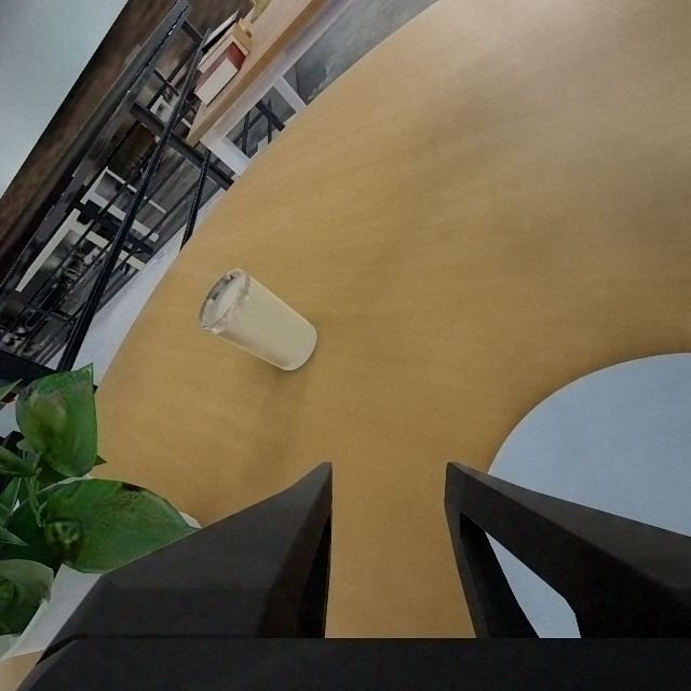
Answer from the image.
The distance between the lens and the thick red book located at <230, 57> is 1215 millimeters.
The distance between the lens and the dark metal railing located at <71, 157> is 1190 millimeters.
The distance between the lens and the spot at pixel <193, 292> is 624 millimeters.
